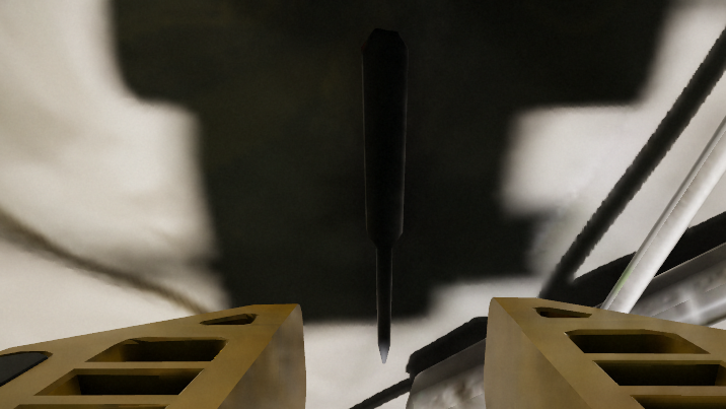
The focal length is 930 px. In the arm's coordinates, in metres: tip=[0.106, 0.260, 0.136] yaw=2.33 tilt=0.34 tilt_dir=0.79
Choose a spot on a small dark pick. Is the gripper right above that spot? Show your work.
Small dark pick: at (383, 202)
Going straight down, the gripper lands at: (394, 147)
Error right in the picture ≈ -0.001 m
Error up in the picture ≈ -0.011 m
Picture right, in the arm's axes = (cos(yaw), sin(yaw)) = (cos(2.33), sin(2.33)) = (-0.688, 0.725)
Picture up, in the arm's axes = (-sin(yaw), cos(yaw)) = (-0.725, -0.688)
Move = error right × picture right + error up × picture up = -0.001 × (-0.688, 0.725) + (-0.011) × (-0.725, -0.688) = (0.009, 0.007) m
New position = tip + move = (0.106, 0.260) + (0.009, 0.007) = (0.115, 0.267) m
Length of the move = √(0.009² + 0.007²) = 0.011 m
Lined up (within 0.02 m)? 0.011 < 0.02, so yes
